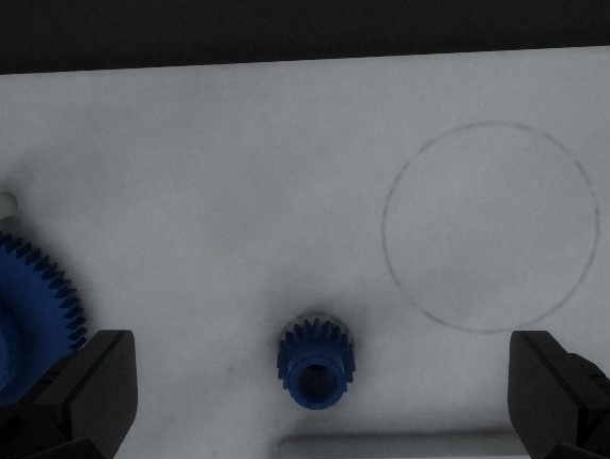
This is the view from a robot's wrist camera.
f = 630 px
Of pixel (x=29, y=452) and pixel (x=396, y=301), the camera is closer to pixel (x=29, y=452).
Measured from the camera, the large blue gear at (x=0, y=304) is 176 mm away.
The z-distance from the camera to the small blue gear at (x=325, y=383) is 181 mm.
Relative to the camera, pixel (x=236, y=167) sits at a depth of 181 mm.
